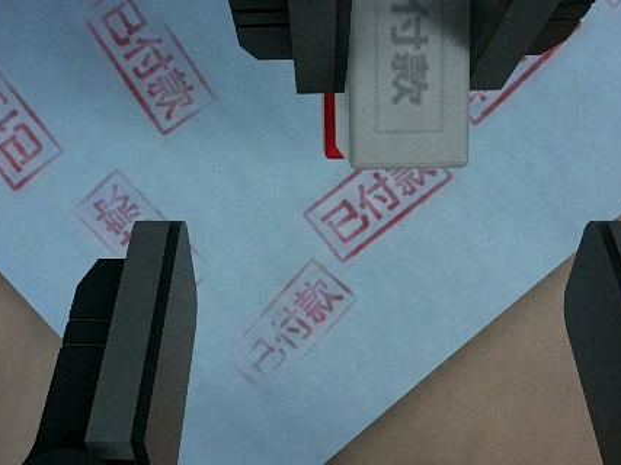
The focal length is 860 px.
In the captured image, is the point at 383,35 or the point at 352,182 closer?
the point at 383,35

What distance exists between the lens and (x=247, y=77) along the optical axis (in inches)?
8.53

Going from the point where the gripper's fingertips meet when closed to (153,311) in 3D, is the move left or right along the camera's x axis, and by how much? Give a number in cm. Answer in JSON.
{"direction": "left", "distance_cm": 3.1}

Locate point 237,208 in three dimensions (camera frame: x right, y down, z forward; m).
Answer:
(-0.019, -0.006, 0.222)

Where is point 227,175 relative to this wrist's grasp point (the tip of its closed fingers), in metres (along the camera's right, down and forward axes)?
(-0.032, -0.021, 0.094)

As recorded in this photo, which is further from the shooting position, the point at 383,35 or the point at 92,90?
the point at 92,90

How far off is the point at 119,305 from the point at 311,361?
12.5cm

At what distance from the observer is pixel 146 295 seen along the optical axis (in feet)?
0.360

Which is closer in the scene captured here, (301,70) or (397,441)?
(301,70)

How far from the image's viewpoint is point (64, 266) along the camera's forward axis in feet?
0.736

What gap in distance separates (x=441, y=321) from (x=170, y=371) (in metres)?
0.127

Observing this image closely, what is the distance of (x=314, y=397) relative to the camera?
9.07 inches

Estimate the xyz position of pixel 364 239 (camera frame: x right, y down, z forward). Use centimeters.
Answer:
(1.4, 0.2, 22.3)

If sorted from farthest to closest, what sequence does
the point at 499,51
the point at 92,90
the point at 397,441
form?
1. the point at 397,441
2. the point at 92,90
3. the point at 499,51

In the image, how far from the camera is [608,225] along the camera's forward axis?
118mm

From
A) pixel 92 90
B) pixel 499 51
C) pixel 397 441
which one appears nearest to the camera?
pixel 499 51

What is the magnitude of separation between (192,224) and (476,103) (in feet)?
0.259

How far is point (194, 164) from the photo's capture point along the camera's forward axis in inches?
8.67

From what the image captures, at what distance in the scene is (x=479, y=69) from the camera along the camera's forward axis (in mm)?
108

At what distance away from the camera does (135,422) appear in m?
0.097

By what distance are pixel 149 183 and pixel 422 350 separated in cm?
8.4

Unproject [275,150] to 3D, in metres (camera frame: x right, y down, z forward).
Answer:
(-0.009, -0.021, 0.220)

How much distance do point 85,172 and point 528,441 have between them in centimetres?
14.0

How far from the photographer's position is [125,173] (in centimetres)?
22.1

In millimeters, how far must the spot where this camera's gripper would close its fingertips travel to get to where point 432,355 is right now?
107

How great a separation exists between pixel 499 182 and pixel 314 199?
48 millimetres

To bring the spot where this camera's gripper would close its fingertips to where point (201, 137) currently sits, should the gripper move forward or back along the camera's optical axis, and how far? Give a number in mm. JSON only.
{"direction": "forward", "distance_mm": 92}
